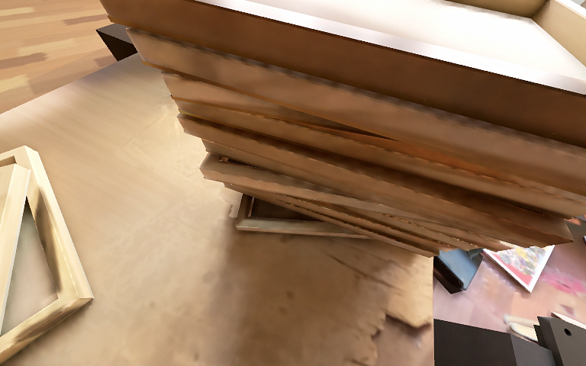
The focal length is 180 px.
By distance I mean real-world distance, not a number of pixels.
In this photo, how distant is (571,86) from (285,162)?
0.104m

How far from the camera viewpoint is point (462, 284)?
278 mm

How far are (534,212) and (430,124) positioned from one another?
9.2 centimetres

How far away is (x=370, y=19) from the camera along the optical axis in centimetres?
9.8

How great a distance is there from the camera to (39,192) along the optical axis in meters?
0.184

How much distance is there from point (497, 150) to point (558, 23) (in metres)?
0.136

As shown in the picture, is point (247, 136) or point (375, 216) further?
point (375, 216)

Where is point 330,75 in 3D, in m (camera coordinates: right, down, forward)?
(0.014, -0.039, 0.065)

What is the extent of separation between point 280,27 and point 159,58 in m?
0.060

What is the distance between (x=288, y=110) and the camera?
0.087 m

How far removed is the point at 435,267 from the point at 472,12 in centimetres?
33.3

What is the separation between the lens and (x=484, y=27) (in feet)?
0.358

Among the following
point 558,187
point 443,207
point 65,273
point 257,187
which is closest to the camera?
point 558,187

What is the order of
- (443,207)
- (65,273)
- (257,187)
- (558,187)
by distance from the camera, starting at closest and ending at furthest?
(558,187) → (443,207) → (257,187) → (65,273)

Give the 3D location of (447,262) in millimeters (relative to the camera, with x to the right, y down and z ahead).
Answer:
(254, 131, 289)

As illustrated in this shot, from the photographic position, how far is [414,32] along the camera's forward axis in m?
0.094

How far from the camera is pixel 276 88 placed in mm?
71

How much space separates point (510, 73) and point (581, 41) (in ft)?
0.368

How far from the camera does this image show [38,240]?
0.563ft

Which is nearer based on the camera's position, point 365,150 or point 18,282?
point 365,150

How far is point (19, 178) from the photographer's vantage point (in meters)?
0.182

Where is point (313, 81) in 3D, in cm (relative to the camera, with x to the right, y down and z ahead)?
(0.8, -3.8, 6.5)

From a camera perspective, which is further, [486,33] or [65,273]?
[65,273]
